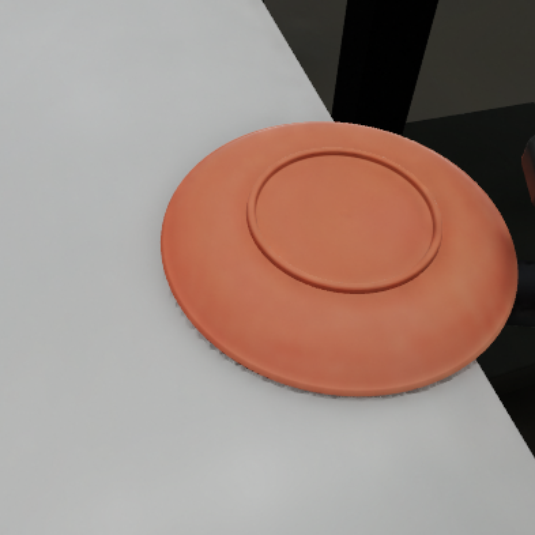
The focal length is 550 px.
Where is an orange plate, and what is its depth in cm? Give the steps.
Position in the image: (392, 278)
Endpoints: (162, 258), (516, 258)
Apparent size = 516 - 162 = 354 px
True size ≈ 9.3 cm
Distance = focal length · true size / apparent size = 550 · 9.3 / 354 = 14.4 cm
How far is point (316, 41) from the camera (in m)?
1.655
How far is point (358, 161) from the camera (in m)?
0.161
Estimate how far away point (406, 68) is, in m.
0.596
